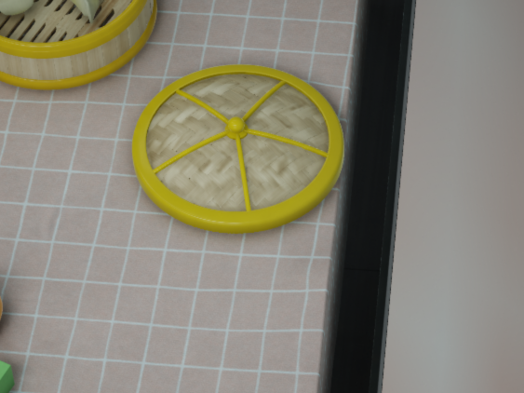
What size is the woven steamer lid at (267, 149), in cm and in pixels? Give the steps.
Physical span ≈ 22.0 cm
Edges: (132, 149), (344, 149)
Apparent span = 344 − 132 = 212 px
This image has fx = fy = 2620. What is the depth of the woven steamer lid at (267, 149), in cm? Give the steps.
Depth = focal length × physical span ÷ apparent span = 2620 × 22.0 ÷ 212 = 271.9 cm
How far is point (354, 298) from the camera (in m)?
3.547
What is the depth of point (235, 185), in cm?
267.1
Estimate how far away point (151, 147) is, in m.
2.720
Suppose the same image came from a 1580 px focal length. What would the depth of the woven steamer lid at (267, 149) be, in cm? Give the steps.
Depth = focal length × physical span ÷ apparent span = 1580 × 22.0 ÷ 212 = 164.0 cm
